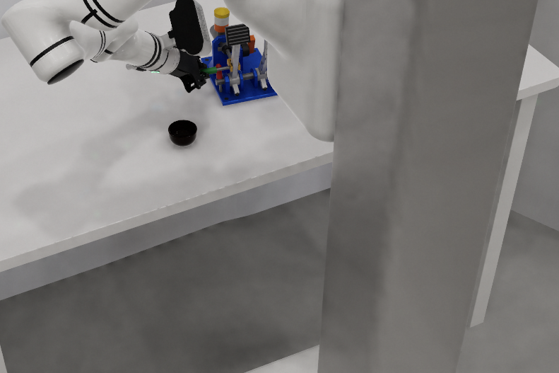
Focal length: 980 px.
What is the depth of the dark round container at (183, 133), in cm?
169.0
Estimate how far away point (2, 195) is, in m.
1.623
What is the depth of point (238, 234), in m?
2.577
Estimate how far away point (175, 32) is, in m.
1.552
